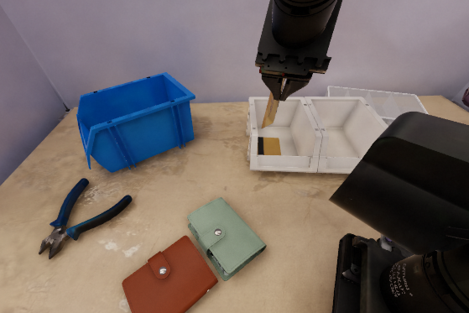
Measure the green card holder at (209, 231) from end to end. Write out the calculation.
Physical size ≈ 10.8 cm
Edge pixels: (199, 207), (246, 264)
Size in the image = √((246 - 199)² + (264 - 207)²) = 74 px
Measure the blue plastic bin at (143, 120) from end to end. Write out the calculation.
Physical size ≈ 22.5 cm
Edge pixels: (81, 138), (190, 109)
Size in the image = √((190 - 81)² + (138 - 109)²) = 113 px
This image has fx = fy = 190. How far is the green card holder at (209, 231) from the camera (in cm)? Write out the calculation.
Distance from the camera = focal length × physical size / size in the image = 190 × 10.8 / 74 = 27.7 cm
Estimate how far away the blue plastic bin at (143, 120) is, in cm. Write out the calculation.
Distance from the camera = focal length × physical size / size in the image = 190 × 22.5 / 113 = 37.8 cm
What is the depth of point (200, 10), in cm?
43.4
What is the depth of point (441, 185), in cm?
9.2
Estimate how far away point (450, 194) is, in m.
0.09
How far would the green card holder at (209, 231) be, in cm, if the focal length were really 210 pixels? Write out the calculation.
Distance from the camera = focal length × physical size / size in the image = 210 × 10.8 / 74 = 30.6 cm
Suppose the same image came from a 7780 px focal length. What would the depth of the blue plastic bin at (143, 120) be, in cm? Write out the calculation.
Distance from the camera = focal length × physical size / size in the image = 7780 × 22.5 / 113 = 1549.1 cm
